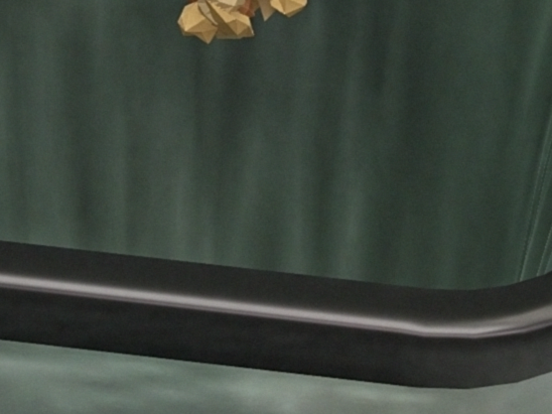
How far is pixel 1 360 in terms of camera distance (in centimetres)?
51.7

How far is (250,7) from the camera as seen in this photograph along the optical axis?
0.615m

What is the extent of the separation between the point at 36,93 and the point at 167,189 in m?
0.037

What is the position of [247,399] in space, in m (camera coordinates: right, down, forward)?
(-0.004, 0.030, 0.516)

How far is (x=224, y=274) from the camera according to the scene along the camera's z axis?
50.4 centimetres

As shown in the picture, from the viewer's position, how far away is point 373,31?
717 mm

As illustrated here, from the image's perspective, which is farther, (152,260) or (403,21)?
(403,21)

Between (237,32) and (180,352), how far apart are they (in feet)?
0.373

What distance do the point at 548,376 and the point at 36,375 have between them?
7.9 cm

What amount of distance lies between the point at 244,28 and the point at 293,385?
0.111 m

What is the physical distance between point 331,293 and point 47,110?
24.7 cm

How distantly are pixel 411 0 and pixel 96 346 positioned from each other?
0.222 m

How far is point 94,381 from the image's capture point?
1.700 ft

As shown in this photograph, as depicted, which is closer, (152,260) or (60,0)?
(152,260)

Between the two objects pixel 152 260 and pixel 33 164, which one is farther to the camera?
pixel 33 164

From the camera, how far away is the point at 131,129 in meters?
0.738

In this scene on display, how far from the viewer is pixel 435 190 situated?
73.9 centimetres

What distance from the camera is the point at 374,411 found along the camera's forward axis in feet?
1.688

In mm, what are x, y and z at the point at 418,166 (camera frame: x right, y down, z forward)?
(31, -9, 736)

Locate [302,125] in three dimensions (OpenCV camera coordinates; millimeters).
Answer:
(6, -18, 731)

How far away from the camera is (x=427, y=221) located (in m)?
0.744
